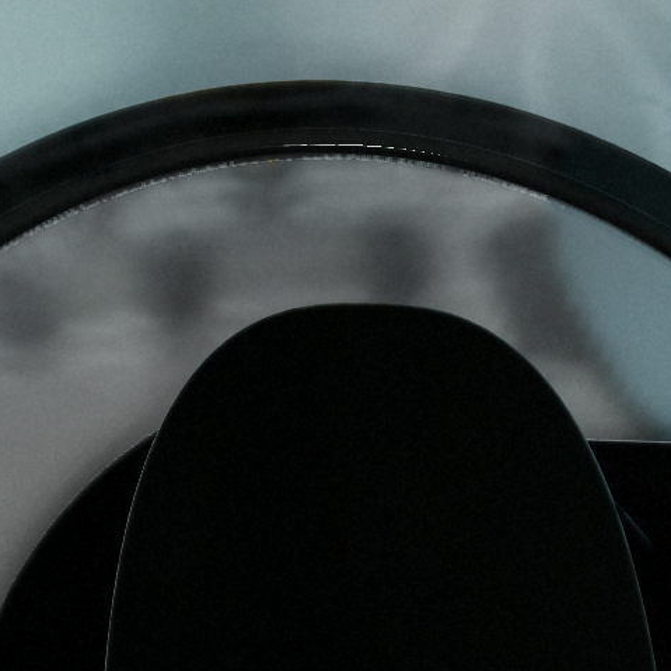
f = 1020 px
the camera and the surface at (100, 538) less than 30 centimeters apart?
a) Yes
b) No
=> a
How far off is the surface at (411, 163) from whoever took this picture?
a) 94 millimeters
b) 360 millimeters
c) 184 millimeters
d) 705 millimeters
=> c
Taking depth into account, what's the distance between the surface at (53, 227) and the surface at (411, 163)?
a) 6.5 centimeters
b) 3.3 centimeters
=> a
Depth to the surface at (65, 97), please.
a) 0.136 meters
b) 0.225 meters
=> b
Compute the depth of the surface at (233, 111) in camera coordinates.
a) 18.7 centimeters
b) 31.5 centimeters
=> a
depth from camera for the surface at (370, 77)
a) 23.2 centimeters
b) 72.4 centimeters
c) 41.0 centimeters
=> a
